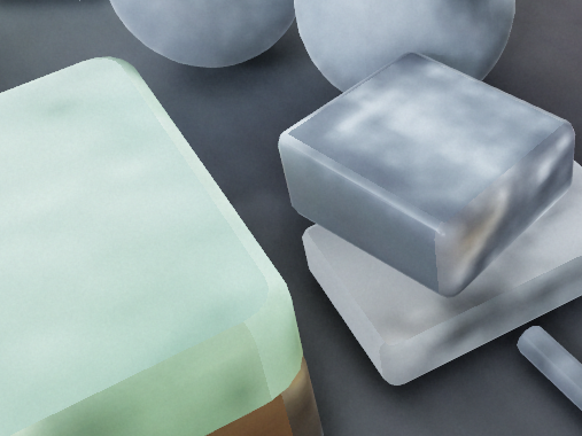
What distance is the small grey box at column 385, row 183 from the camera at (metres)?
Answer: about 0.170 meters
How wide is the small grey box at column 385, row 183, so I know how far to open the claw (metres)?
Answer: about 0.051 meters
